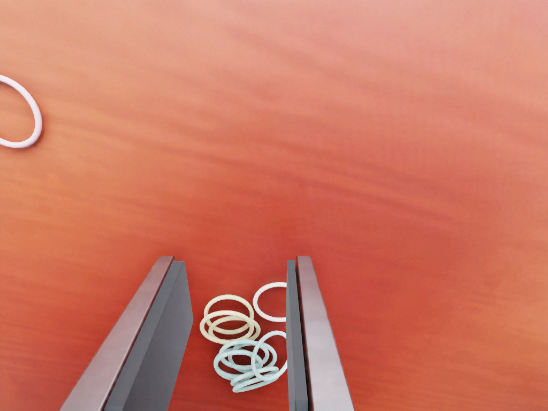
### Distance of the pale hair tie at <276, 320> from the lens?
Around 129 mm.

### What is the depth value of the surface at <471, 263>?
Approximately 119 mm.

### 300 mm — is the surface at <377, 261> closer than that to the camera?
Yes

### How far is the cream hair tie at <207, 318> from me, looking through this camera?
Roughly 121 mm.

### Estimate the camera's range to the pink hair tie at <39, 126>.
Maybe 94 mm.

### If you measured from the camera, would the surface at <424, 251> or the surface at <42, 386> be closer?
That's the surface at <424, 251>.

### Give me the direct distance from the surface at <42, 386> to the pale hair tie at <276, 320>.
Roughly 119 mm.

